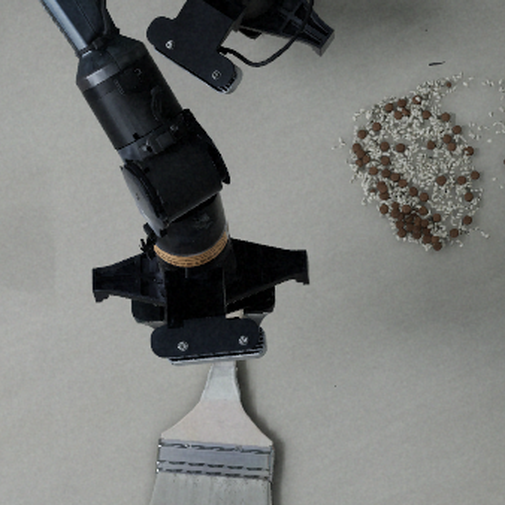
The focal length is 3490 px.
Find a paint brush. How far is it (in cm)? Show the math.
Pixel: (200, 492)
Endpoints: (158, 440), (274, 449)
Size in pixels = sqrt((274 - 158)^2 + (449 - 440)^2) = 116 px
Physical size: about 9.4 cm
Depth = focal length * physical size / size in pixels = 3490 * 9.4 / 116 = 282.8 cm
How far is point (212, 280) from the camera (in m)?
2.586
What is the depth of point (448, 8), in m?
2.908
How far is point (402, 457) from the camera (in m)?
2.804
